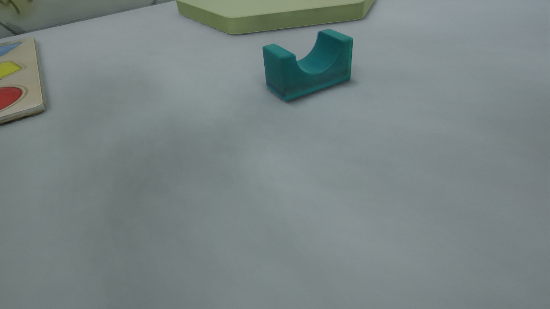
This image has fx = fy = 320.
Estimate the distance from the camera to the point at (421,131).
192 millimetres.
Estimate how far from the lens the point at (161,37) is.
378 millimetres.
Along the viewing direction, how far away is the point at (410,166)?
169 millimetres.
Of the point at (319,124) and the point at (534,255), which one is farther from the camera?
The point at (319,124).
Can you tell me whether the point at (332,169) or the point at (496,307) is closer to the camera?
The point at (496,307).
Measure the point at (319,124) to the point at (161,37), straight line.
262 millimetres.
